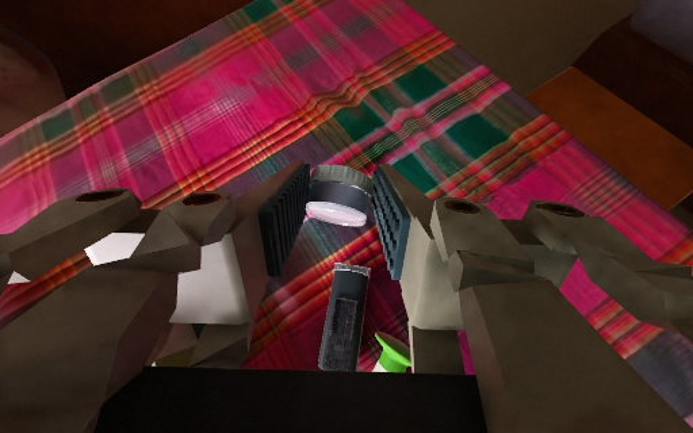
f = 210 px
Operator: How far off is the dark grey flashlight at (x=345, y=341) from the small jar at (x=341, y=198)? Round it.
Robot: 4 inches
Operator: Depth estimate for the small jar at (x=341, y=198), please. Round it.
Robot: 3 inches
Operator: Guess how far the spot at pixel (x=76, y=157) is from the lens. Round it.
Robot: 9 inches
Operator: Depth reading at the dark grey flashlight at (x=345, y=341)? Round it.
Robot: 6 inches
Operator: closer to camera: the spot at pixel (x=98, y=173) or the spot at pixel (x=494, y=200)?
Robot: the spot at pixel (x=494, y=200)
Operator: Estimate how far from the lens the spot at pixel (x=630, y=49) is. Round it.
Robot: 29 inches
